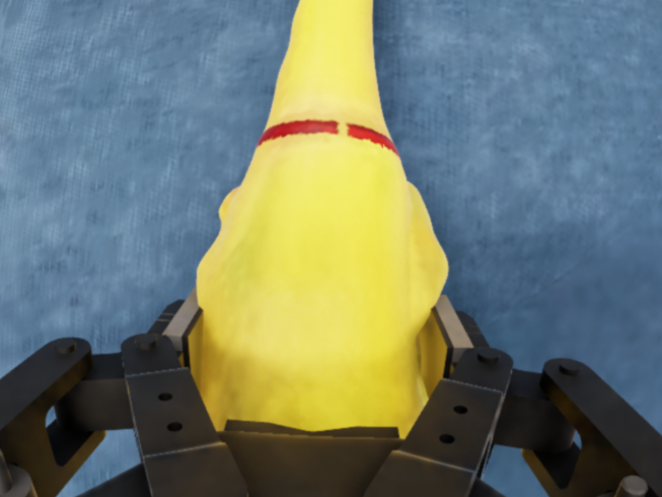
[request] From this vantage point, how far off is the surface at (185, 82), in centimeters?
[reply] 19.6 cm
[request] Distance from camera: which is greater, the surface at (349, 281) or the surface at (566, 189)?
[reply] the surface at (566, 189)
[request] In three-dimensional space, how far apart are the surface at (91, 287) and the surface at (566, 189), in centimeters?
[reply] 19.6 cm
[request] From this vantage point, how far off is the surface at (560, 457), in centimeters?
[reply] 10.3 cm
